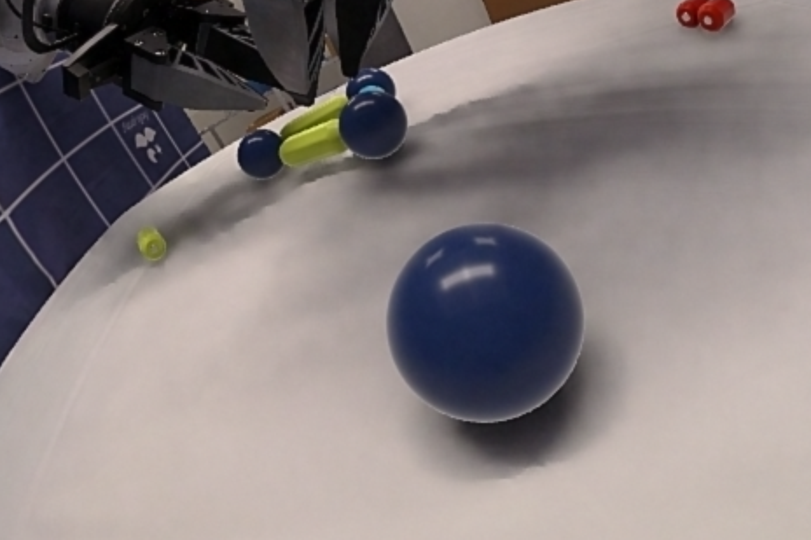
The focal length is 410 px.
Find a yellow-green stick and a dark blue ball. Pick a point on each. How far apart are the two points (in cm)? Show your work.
Yellow-green stick: pixel (298, 156), depth ≈ 22.3 cm
Dark blue ball: pixel (472, 297), depth ≈ 5.5 cm
Difference in the image plane ≈ 9.2 cm
Depth difference = 22.3 - 5.5 = 16.8 cm
Total distance = sqrt(difference in the image plane^2 + depth difference^2) = sqrt(9.2^2 + 16.8^2) = 19.2 cm
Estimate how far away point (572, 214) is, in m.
0.110
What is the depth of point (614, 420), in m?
0.062
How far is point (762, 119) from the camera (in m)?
0.100
